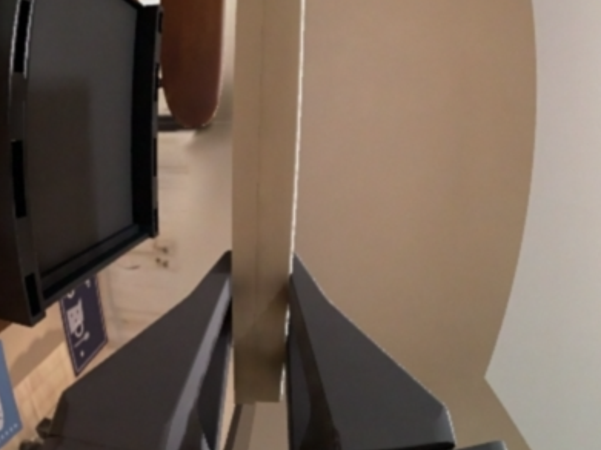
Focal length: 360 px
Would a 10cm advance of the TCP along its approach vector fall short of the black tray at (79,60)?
yes
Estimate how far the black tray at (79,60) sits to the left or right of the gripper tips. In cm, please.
21.6cm left
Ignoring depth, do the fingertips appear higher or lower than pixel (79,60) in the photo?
lower
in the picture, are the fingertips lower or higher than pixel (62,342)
higher
